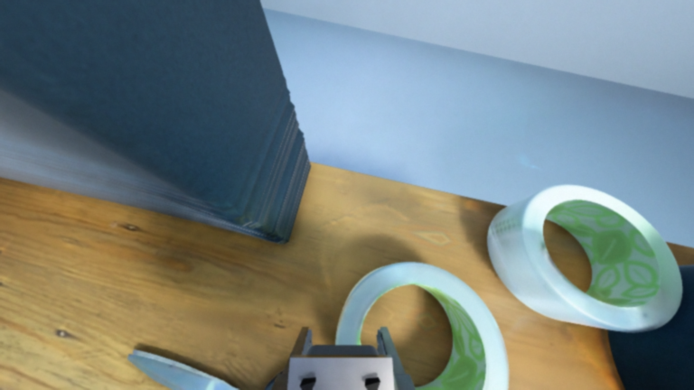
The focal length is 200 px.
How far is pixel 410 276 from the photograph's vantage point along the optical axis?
143mm

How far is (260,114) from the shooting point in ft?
0.357

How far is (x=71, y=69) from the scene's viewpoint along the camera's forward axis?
4.1 centimetres

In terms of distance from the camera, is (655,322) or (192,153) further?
(655,322)

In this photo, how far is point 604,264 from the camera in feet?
0.586

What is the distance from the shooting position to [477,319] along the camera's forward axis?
13.3cm

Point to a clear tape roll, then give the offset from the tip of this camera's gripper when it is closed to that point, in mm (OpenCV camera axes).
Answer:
(485, 367), offset (85, 9, -11)

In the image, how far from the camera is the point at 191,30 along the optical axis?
2.53 inches

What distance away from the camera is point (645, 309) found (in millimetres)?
136

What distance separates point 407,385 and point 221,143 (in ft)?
0.431

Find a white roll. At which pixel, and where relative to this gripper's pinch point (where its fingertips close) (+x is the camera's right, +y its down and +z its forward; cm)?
[647,279], offset (21.9, -3.4, 1.3)

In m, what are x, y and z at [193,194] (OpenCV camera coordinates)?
(-0.062, 0.000, 0.083)

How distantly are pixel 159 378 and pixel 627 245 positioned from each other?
1.232ft

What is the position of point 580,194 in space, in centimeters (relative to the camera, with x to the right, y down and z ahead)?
(19.0, 0.0, 16.6)

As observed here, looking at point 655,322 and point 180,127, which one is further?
point 655,322

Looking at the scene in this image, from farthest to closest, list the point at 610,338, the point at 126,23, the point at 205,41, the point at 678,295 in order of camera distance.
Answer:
1. the point at 610,338
2. the point at 678,295
3. the point at 205,41
4. the point at 126,23

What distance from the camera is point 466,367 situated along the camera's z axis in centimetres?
14.0

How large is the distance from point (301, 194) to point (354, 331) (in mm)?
131

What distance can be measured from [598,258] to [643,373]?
0.265ft
